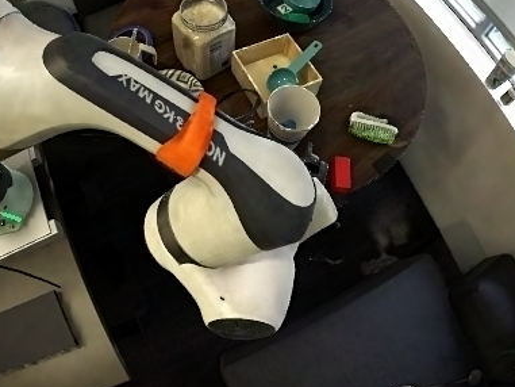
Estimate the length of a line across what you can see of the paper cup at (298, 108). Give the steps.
Real span: about 8.9 cm
Edges: (267, 108), (320, 108)
Span in pixels = 320 - 267 = 53 px
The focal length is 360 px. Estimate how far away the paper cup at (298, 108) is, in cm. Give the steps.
Depth = focal length * real span / span in pixels = 360 * 8.9 / 53 = 60.5 cm
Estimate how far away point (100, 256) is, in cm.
155.9
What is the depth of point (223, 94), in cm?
71.4
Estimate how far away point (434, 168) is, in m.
1.48
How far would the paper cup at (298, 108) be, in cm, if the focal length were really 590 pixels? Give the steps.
Depth = focal length * real span / span in pixels = 590 * 8.9 / 53 = 99.1 cm
